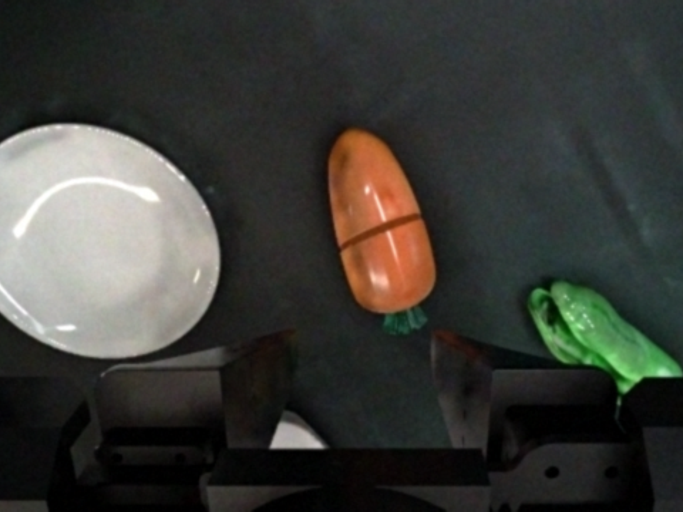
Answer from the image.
Question: In the tool frame, what's the up/down move from the current aim to the white round plate at pixel (67, 275)?
Answer: up by 5 mm

Question: In the tool frame, what's the up/down move from the current aim to the orange toy vegetable at pixel (387, 252)?
A. down by 25 mm B. up by 25 mm
Answer: B

Question: In the tool frame, what's the up/down move from the current aim to the surface at (535, 349)?
A. up by 36 mm B. down by 36 mm
Answer: B

